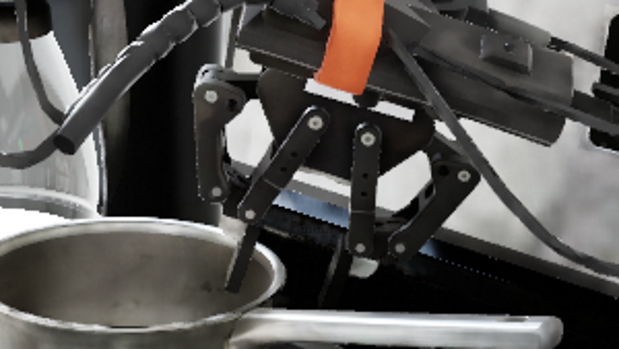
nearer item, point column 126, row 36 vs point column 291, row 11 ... point column 291, row 11
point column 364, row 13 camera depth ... 69 centimetres
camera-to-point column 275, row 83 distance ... 80 centimetres
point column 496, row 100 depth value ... 70 centimetres
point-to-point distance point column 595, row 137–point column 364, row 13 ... 21 centimetres
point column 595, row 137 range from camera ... 86 centimetres
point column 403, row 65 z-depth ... 69 centimetres
